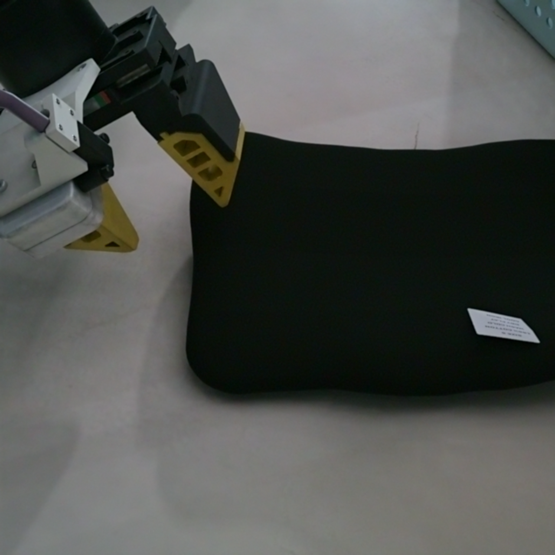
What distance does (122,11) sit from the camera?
2.654 feet

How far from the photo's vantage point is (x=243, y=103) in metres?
0.743

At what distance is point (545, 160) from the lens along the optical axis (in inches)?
26.47

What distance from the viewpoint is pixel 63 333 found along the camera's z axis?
1.966 ft

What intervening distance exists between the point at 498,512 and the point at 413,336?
0.312 ft

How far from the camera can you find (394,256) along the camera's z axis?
62.4cm

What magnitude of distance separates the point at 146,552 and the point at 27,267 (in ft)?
0.632

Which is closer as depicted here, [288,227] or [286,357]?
[286,357]

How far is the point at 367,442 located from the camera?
0.561 m

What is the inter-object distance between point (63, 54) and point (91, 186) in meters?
0.074

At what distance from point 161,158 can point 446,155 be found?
0.568 ft

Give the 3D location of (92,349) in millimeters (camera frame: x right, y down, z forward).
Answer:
(-96, 38, 593)

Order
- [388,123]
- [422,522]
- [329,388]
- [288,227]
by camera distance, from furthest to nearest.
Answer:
[388,123] > [288,227] > [329,388] > [422,522]

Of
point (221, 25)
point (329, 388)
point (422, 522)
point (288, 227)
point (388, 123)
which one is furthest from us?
point (221, 25)

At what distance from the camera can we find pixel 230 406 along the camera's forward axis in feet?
1.877

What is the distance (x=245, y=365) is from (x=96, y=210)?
0.120 metres

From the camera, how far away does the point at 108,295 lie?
2.033 feet

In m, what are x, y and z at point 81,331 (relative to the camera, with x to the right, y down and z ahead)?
(-0.103, 0.029, 0.601)

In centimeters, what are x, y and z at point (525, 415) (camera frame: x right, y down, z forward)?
(12.6, 7.0, 57.8)

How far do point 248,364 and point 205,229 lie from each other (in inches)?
3.38

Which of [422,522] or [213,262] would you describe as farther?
[213,262]

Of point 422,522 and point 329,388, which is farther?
point 329,388

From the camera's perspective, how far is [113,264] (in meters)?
0.636
